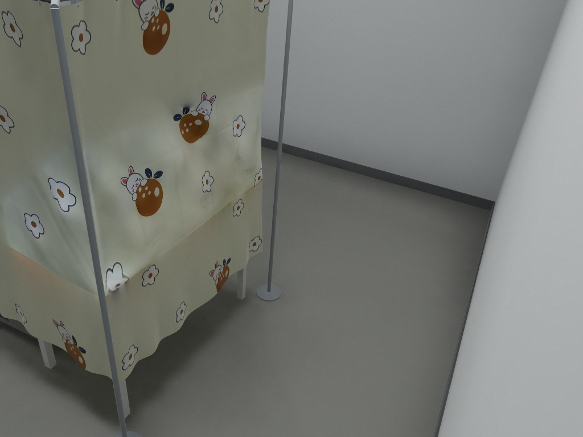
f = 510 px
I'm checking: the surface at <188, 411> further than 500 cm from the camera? no
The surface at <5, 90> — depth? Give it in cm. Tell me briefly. Around 147 cm.
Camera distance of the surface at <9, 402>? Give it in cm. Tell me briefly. Roughly 214 cm from the viewpoint.
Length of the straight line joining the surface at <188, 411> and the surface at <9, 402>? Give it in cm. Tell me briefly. 75 cm
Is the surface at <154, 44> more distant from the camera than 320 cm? no
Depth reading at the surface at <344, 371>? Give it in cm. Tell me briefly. The camera is 243 cm from the surface at <344, 371>.
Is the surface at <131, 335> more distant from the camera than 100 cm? yes
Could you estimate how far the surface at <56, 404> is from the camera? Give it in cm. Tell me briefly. 215 cm.
